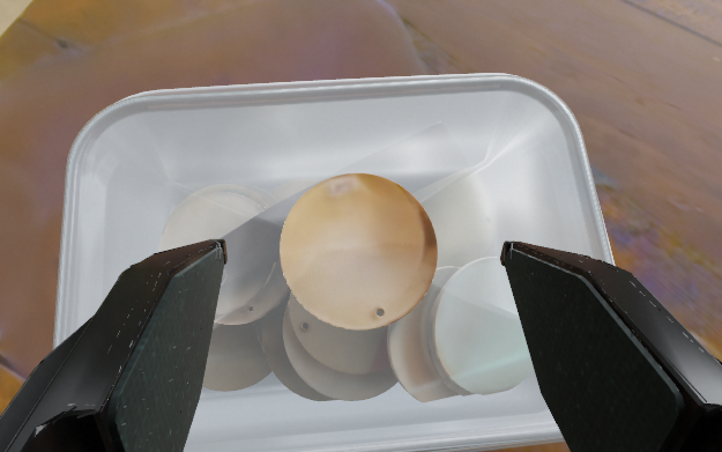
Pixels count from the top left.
Query: What's the z-distance of the clear plastic container at (337, 81) from the camera?
Result: Estimated at 16.1 cm.
Query: what depth is the point at (384, 288) at
Result: That's 14.0 cm.
Query: Work out how far the point at (389, 209) is from the camera's viewpoint.
Result: Close to 14.6 cm.
Query: what depth is the point at (317, 79) at
Result: The depth is 21.7 cm.
Query: How far away from the viewer does the point at (184, 29) sit?
Result: Approximately 21.8 cm.
Query: How far off is the point at (172, 428) from whoever took this picture?
Result: I'd say 6.8 cm.
Query: need distance the clear plastic container at (337, 81) to the point at (384, 288)
Result: Roughly 7.5 cm in a straight line.
